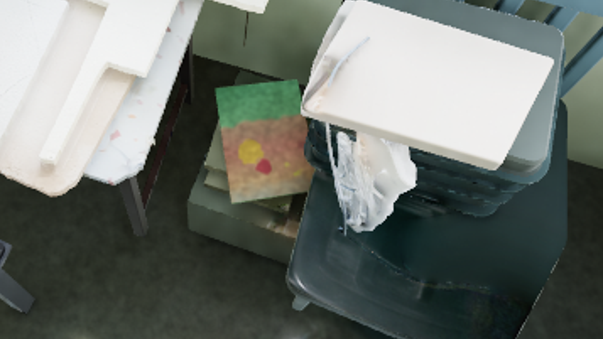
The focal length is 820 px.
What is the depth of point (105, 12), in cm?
161.4
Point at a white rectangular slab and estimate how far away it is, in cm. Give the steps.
Pixel: (470, 78)
Endpoints: (324, 55), (525, 116)
Apparent size = √((525 − 324)² + (116 − 55)²) = 210 px
Real size ≈ 35.3 cm
Distance = focal length × real size ÷ apparent size = 820 × 35.3 ÷ 210 = 137.8 cm
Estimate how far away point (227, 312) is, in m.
2.055
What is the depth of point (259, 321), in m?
2.045
